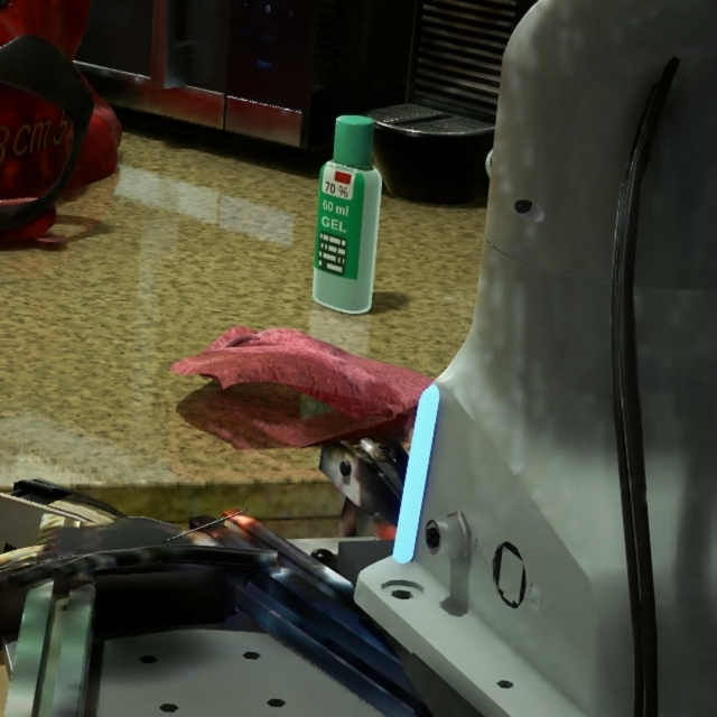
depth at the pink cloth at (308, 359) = 104.7 centimetres
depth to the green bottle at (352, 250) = 123.7 centimetres
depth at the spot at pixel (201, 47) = 159.3 centimetres
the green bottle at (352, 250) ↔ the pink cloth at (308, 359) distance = 20.1 centimetres
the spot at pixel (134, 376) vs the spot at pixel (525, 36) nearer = The spot at pixel (525, 36)
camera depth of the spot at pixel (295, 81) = 154.6 centimetres
